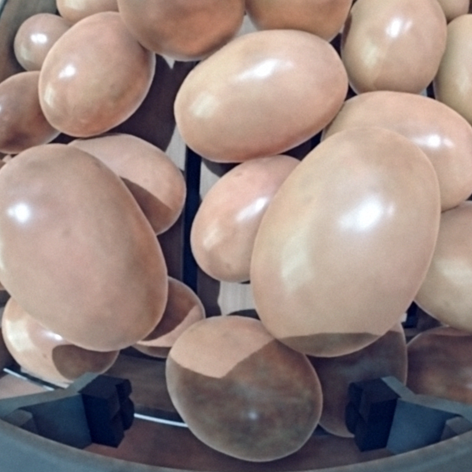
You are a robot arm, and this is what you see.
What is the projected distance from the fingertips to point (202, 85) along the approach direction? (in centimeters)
2.1 cm

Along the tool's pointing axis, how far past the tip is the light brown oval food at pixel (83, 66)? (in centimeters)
0.8 cm

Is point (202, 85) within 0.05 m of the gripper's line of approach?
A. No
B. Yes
A

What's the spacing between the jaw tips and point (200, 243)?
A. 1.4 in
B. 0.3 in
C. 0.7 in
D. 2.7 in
D

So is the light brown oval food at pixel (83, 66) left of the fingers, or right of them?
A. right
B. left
B

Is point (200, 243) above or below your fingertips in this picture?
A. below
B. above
B

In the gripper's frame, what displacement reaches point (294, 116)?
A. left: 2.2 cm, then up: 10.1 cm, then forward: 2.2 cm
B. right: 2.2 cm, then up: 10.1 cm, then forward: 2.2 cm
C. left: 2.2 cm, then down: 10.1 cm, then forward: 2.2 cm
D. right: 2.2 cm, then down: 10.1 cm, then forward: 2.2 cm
B

